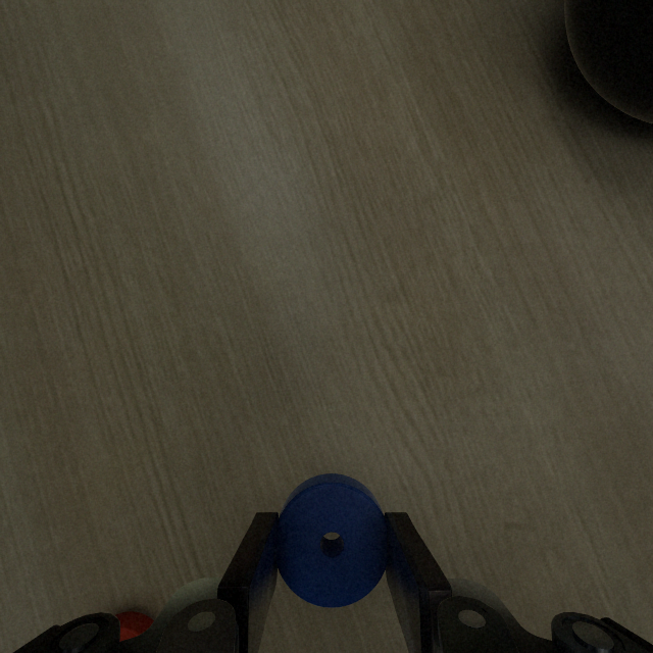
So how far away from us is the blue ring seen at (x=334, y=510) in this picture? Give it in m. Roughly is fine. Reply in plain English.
0.10m from the camera.
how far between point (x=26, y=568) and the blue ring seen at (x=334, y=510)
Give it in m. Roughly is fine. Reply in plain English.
Approximately 0.17m.
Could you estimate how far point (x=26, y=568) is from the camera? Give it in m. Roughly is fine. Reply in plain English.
The depth is 0.15m.
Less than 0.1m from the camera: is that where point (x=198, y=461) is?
Nope
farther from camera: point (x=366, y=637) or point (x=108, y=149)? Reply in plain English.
The farther one is point (x=108, y=149).
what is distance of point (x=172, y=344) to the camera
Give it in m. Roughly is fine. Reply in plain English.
About 0.16m.
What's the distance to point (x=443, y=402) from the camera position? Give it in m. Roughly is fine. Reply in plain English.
0.16m from the camera.
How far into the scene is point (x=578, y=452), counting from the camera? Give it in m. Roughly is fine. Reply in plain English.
0.16m, roughly.
